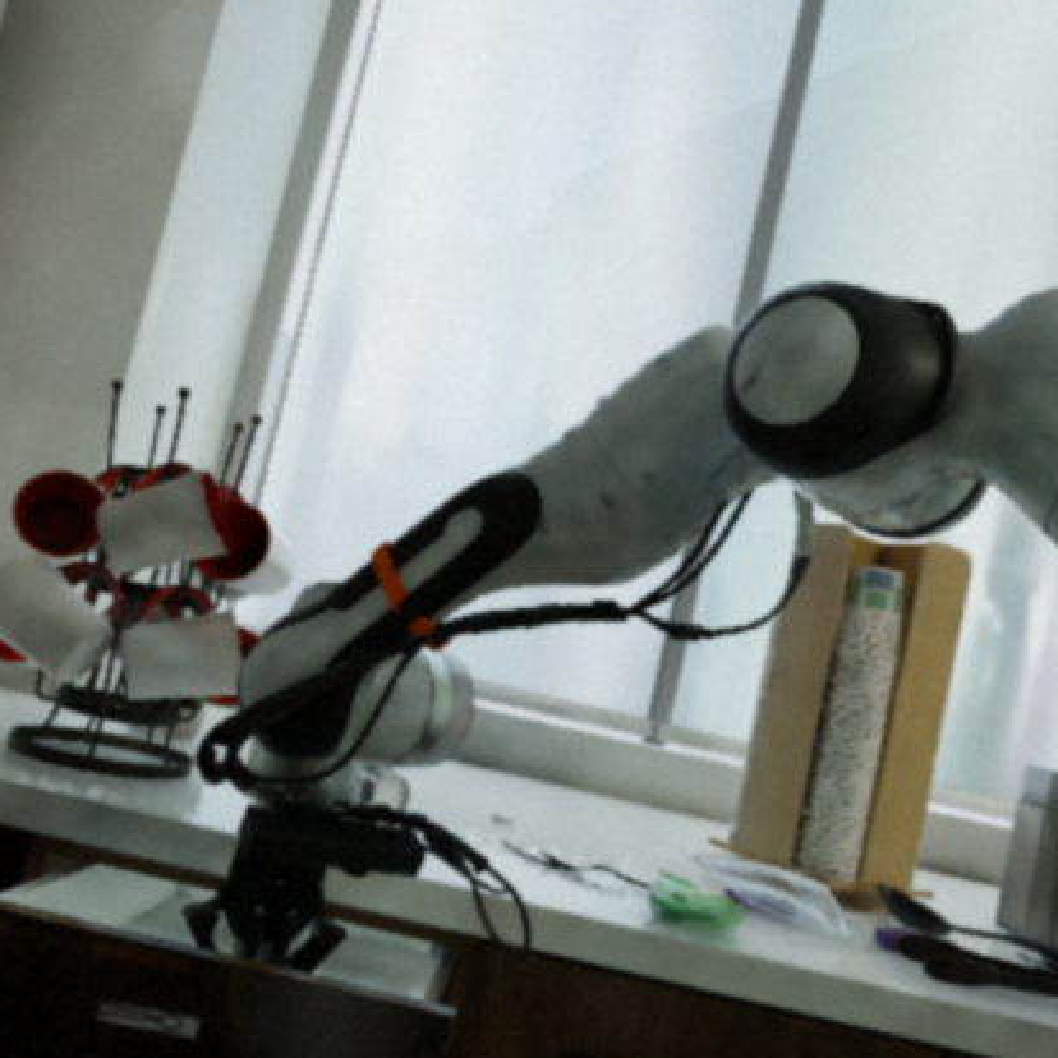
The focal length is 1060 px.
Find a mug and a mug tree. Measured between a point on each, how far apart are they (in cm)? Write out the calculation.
Mug: pixel (162, 520), depth ≈ 103.8 cm
Mug tree: pixel (106, 709), depth ≈ 109.3 cm
Gap across the image ≈ 20.7 cm
Depth gap = 109.3 - 103.8 = 5.5 cm
Distance = √(gap across the image² + depth gap²) = √(20.7² + 5.5²) = 21.4 cm
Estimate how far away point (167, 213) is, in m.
1.63
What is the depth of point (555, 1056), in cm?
92.2
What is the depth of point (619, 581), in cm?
70.4
